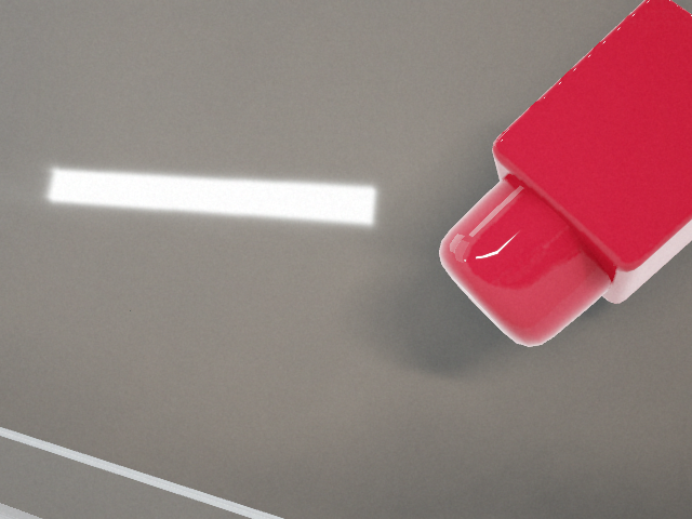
<question>Estimate depth: the red block @ (x=584, y=231).
A) 6.8 cm B) 11.0 cm</question>
<answer>B</answer>
<question>What is the distance between the camera and the point at (x=596, y=184)?
A) 11.0 cm B) 5.8 cm</question>
<answer>A</answer>
<question>What's the camera's distance to the point at (x=597, y=185)?
A) 7.5 cm B) 16.3 cm C) 11.0 cm</question>
<answer>C</answer>
<question>What's the z-distance of the point at (x=603, y=56) from the camera?
A) 11.5 cm B) 18.8 cm</question>
<answer>A</answer>
<question>Tell me if the point at (x=563, y=236) is beyond 19 cm from the camera.
A) No B) Yes</question>
<answer>A</answer>
<question>Guess how far the point at (x=544, y=335) is from the lens.
A) 17.8 cm B) 11.9 cm</question>
<answer>B</answer>
<question>Tell me the distance from the viewpoint to the point at (x=598, y=205).
A) 11.0 cm B) 7.3 cm C) 16.5 cm</question>
<answer>A</answer>
<question>Give me the range from the camera to the point at (x=691, y=31).
A) 18.8 cm B) 11.2 cm</question>
<answer>B</answer>
